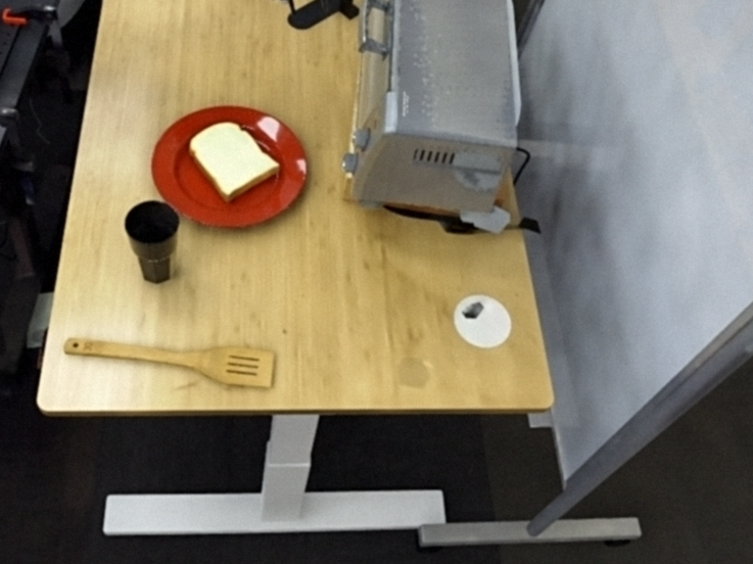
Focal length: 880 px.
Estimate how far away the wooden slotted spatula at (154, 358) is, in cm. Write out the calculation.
True span ~ 29.7 cm
Edges: (64, 352), (272, 368)
Apparent span = sqrt((272 - 64)**2 + (368 - 352)**2) = 209 px
Depth = focal length * true span / apparent span = 880 * 29.7 / 209 = 125.1 cm
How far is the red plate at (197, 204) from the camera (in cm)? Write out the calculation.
True span ~ 25.7 cm
Edges: (151, 166), (307, 166)
Apparent span = 307 - 151 = 156 px
Depth = focal length * true span / apparent span = 880 * 25.7 / 156 = 145.0 cm
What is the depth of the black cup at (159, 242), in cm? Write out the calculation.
True span ~ 7.0 cm
Edges: (128, 242), (178, 242)
Apparent span = 178 - 128 = 50 px
Depth = focal length * true span / apparent span = 880 * 7.0 / 50 = 123.2 cm
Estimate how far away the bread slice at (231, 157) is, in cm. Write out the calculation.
True span ~ 10.6 cm
Edges: (207, 178), (254, 140)
Apparent span = sqrt((254 - 207)**2 + (178 - 140)**2) = 60 px
Depth = focal length * true span / apparent span = 880 * 10.6 / 60 = 155.5 cm
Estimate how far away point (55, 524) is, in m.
1.869
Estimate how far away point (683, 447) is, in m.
2.194
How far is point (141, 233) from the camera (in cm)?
131.2
